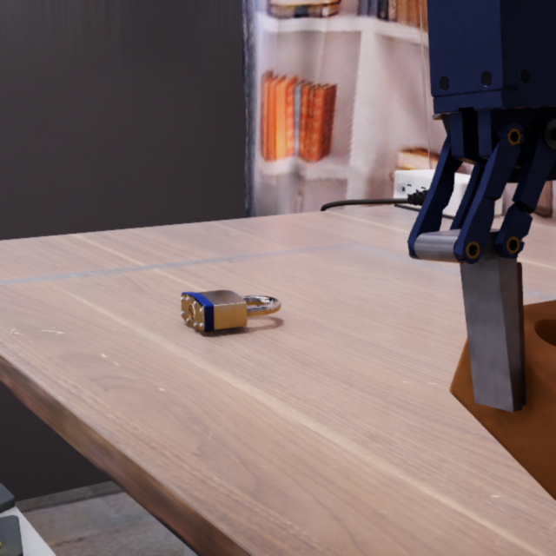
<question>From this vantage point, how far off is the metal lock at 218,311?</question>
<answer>0.87 metres</answer>
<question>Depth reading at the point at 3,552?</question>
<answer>1.72 metres</answer>
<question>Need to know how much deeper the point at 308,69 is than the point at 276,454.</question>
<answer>0.99 metres</answer>
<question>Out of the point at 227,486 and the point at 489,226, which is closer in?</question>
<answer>The point at 489,226</answer>
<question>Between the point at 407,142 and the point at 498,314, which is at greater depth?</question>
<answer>The point at 407,142</answer>
